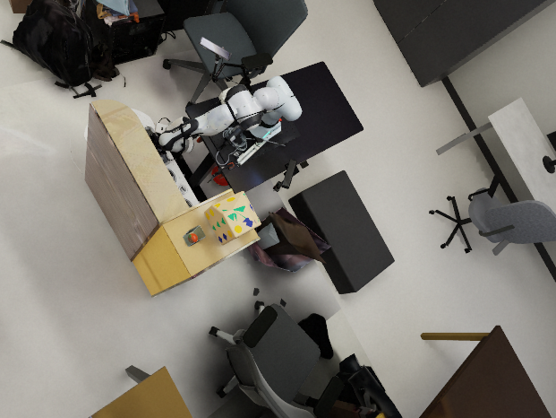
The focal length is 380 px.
**Question:** How far is the backpack located at <69, 47> from me, looking through this camera?
**Answer:** about 2.33 meters

**Question:** What's the range from the camera to pixel <183, 7>?
**Answer:** about 2.93 meters

**Question:** Compute the depth of the transparent container located at <191, 242> in camera coordinates.
**Answer:** about 1.61 meters

**Question:** The folded cloths located at <121, 10> nearer to the lens than the house-shaped box located at <231, 225>? Yes or no?
**Answer:** no

**Question:** In this photo, does the brown carton located at <290, 243> lie less than 5.8 meters from the point the shot was taken from? Yes or no?
**Answer:** yes

**Question:** What's the depth of the chair located at <274, 335> in this frame?
**Answer:** about 2.35 meters

**Question:** Estimate how far from the lens pixel <331, 186> is.
**Answer:** about 3.15 meters

**Question:** Please verify whether the lens is less than 5 meters from pixel <216, 158>. Yes or no?
**Answer:** yes

